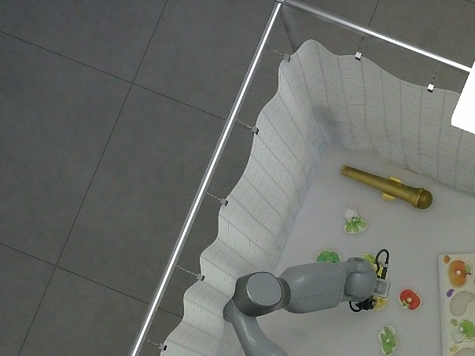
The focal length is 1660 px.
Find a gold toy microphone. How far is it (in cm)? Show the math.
Position in the image: (414, 193)
Edges: (352, 167), (431, 204)
Apparent size = sqrt((431 - 352)**2 + (204 - 167)**2) = 87 px
Actual size ~ 22.1 cm
Depth = focal length * actual size / apparent size = 1660 * 22.1 / 87 = 421.7 cm
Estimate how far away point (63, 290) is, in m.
4.980
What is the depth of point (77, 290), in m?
4.977
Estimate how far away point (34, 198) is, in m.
5.013
